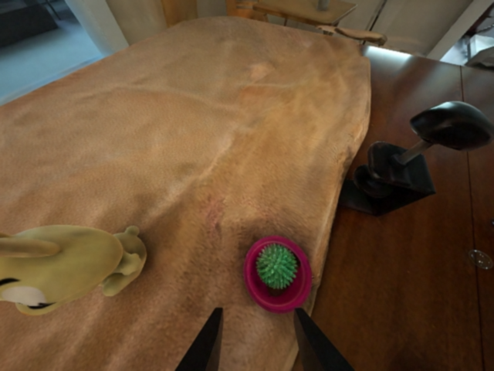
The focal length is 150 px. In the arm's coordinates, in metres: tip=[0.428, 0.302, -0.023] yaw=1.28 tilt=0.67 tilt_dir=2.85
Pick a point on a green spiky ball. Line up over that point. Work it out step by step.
Green spiky ball: at (281, 262)
Where the gripper would land: (254, 300)
Gap right in the image ≈ 0.024 m
Gap up in the image ≈ 0.028 m
Image right, in the arm's axes = (cos(yaw), sin(yaw)) = (cos(1.28), sin(1.28)) = (0.287, 0.958)
Image up, in the arm's axes = (-sin(yaw), cos(yaw)) = (-0.958, 0.287)
Move = gap right × image right + gap up × image up = 0.024 × (0.287, 0.958) + 0.028 × (-0.958, 0.287) = (-0.020, 0.031) m
Target = tip + move = (0.428, 0.302) + (-0.020, 0.031) = (0.408, 0.333) m
Distance to move = √((-0.020)² + 0.031²) = 0.037 m
Lined up before the move (within 0.02 m)? 0.037 ≥ 0.02, so no
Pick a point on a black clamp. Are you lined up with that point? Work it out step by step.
Black clamp: at (375, 186)
Where the gripper would land: (254, 300)
Gap right in the image ≈ 0.134 m
Gap up in the image ≈ 0.102 m
Image right, in the arm's axes = (cos(yaw), sin(yaw)) = (cos(1.28), sin(1.28)) = (0.287, 0.958)
Image up, in the arm's axes = (-sin(yaw), cos(yaw)) = (-0.958, 0.287)
Move = gap right × image right + gap up × image up = 0.134 × (0.287, 0.958) + 0.102 × (-0.958, 0.287) = (-0.059, 0.158) m
Target = tip + move = (0.428, 0.302) + (-0.059, 0.158) = (0.369, 0.460) m
Distance to move = √((-0.059)² + 0.158²) = 0.169 m
Lined up (within 0.02 m)? 0.169 ≥ 0.02, so no
